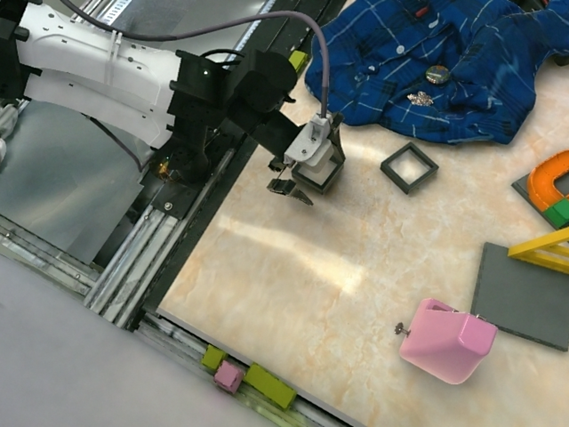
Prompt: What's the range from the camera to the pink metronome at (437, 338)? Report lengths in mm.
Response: 450mm

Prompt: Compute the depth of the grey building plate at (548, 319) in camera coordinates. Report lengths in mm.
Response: 571mm

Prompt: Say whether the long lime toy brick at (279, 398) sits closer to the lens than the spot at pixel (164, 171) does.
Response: Yes

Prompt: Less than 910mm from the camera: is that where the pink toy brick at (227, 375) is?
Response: Yes

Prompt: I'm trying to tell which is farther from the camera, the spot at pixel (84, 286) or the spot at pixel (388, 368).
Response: The spot at pixel (84, 286)

